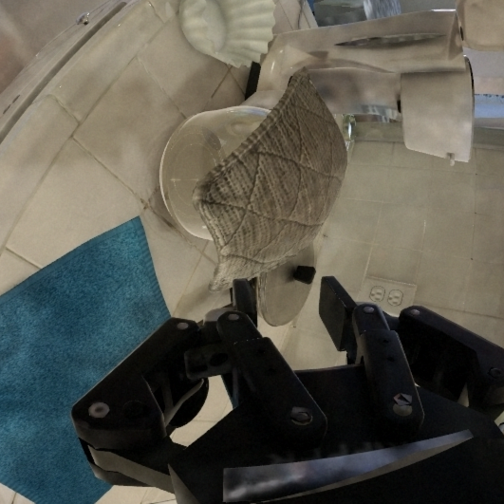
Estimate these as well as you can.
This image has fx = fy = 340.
### Q: fingertip offset to the white coffee filter near <239, 34> in gripper frame? Answer in a sentence.
Measured from the fingertips in the gripper frame, the white coffee filter near <239, 34> lies 10 millimetres left, 230 millimetres up and 300 millimetres forward.

### To center the beige quilted pot holder near <303, 187> on the gripper's axis, what sideways and vertical motion is required? Answer in a sentence.
The in-plane displacement between the gripper axis and the beige quilted pot holder near <303, 187> amounts to 38 millimetres right and 38 millimetres up.

### Is the point at <234, 57> left or right of the gripper, and by how much? Answer in a sentence.
The sideways correction needed to align the end effector with the point at <234, 57> is 17 millimetres left.

### how far do the fingers have to go forward to get to the beige quilted pot holder near <303, 187>
Answer in a sentence.
The approach depth from the fingertips to the beige quilted pot holder near <303, 187> is about 131 millimetres.

### Is the point at <69, 282> positioned to the left or right of the gripper in this frame? Answer in a sentence.
Measured against the claw, the point at <69, 282> lies left.

### What is the projected distance from the fingertips to the point at <234, 57> along the approach direction? Answer in a sentence.
Projected onto the approach axis, the distance from the fingertips to the point at <234, 57> comes to 274 millimetres.

